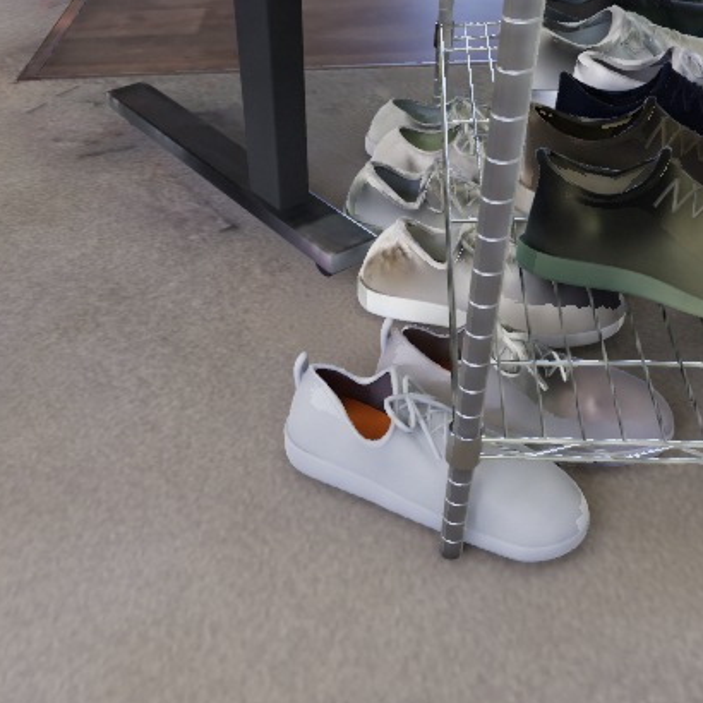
<question>What is the distance between the camera and pixel (379, 468)?</question>
<answer>Pixel (379, 468) is at a depth of 77.6 centimetres.</answer>
<question>How far off is the olive shoe @ (576, 227) from the white shoe @ (350, 414)?</question>
<answer>The distance separating the white shoe @ (350, 414) and the olive shoe @ (576, 227) is roughly 27.3 centimetres.</answer>
<question>Could you tell me how far apart pixel (511, 422) and pixel (261, 191) really are?</question>
<answer>The straight-line distance between pixel (511, 422) and pixel (261, 191) is 51.9 centimetres.</answer>
<question>Is the camera more than 100 centimetres away from pixel (669, 256)? True or false?</question>
<answer>False.</answer>
<question>Find the distance between pixel (379, 468) and pixel (354, 434).</question>
<answer>The real-world distance between pixel (379, 468) and pixel (354, 434) is approximately 4.1 centimetres.</answer>
